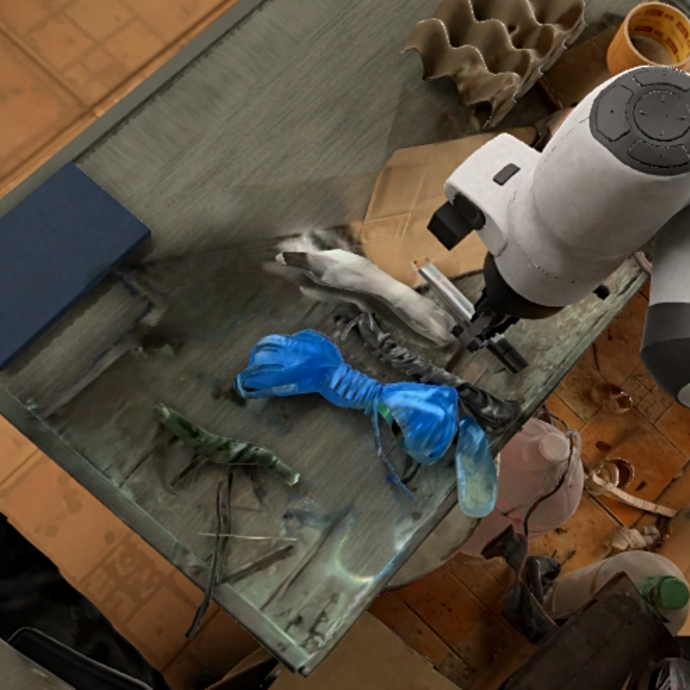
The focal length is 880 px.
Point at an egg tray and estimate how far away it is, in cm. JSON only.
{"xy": [503, 21], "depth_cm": 88.2}
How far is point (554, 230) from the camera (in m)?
0.549
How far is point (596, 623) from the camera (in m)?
1.186
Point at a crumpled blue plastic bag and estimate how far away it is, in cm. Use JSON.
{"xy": [406, 403], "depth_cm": 76.6}
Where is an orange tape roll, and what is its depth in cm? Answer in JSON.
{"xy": [623, 58], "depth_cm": 90.4}
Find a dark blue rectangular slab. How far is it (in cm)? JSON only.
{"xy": [45, 234], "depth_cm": 77.9}
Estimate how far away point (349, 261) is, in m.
0.808
